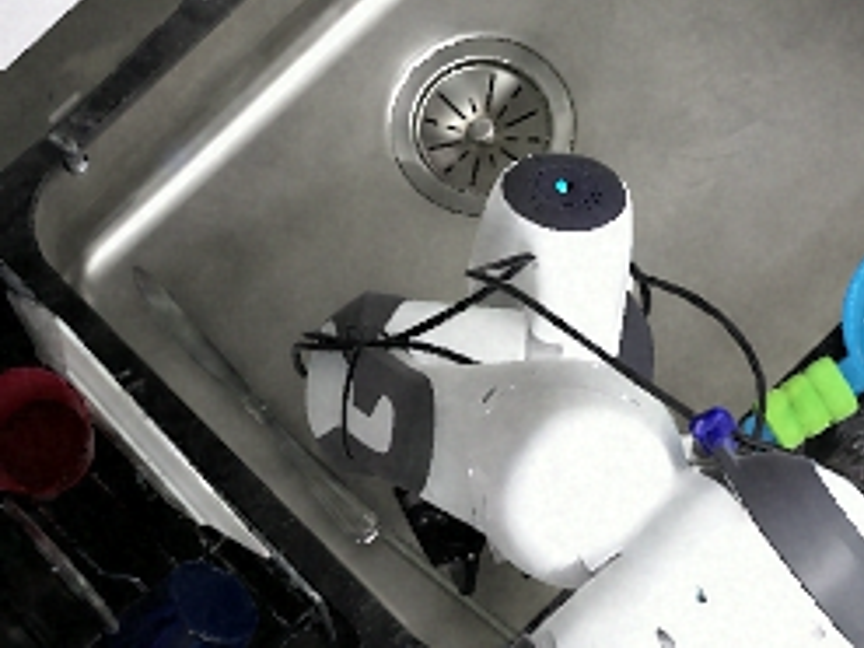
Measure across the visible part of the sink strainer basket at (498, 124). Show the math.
True size ≈ 8.1 cm
Edge pixels: (427, 163), (531, 87)
Apparent size = √((531 − 427)² + (163 − 87)²) = 129 px
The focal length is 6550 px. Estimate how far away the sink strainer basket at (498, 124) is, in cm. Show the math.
Distance = focal length × true size / apparent size = 6550 × 8.1 / 129 = 411.3 cm
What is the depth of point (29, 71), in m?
3.431
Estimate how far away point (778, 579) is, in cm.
315.7
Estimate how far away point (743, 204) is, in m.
4.064
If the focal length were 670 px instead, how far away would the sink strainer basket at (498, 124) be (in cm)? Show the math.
Distance = focal length × true size / apparent size = 670 × 8.1 / 129 = 42.1 cm
